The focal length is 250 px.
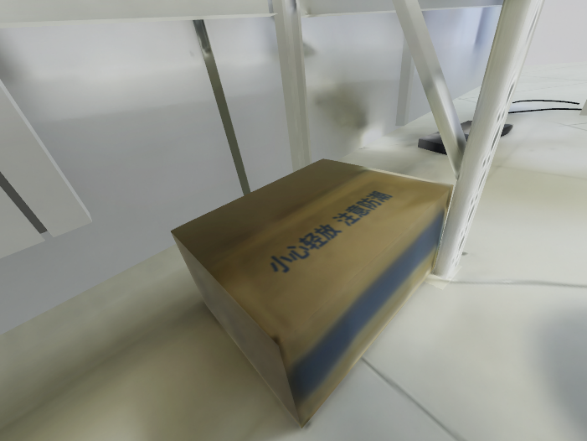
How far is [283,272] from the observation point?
269 millimetres

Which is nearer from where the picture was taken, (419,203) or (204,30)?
(419,203)

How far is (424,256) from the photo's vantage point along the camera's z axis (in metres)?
0.399

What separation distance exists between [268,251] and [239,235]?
0.205 feet

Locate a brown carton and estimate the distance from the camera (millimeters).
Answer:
[316, 262], 277 millimeters

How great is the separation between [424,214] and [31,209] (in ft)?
1.938

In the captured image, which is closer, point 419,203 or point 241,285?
point 241,285

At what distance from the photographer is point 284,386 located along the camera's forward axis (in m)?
0.253

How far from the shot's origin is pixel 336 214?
356mm

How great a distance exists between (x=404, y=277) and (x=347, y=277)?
157 millimetres

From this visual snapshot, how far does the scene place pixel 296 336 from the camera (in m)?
0.213

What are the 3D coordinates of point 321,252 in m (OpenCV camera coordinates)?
(0.032, 0.038, 0.289)

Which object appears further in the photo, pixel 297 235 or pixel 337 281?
pixel 297 235

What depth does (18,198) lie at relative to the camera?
14.63 inches

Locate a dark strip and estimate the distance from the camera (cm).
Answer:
(213, 74), 56.3 cm

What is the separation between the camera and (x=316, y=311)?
22.3cm

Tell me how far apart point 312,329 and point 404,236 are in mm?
166

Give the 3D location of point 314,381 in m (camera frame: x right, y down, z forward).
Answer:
(0.023, 0.176, 0.269)

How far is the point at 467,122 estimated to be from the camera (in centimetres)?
112.5
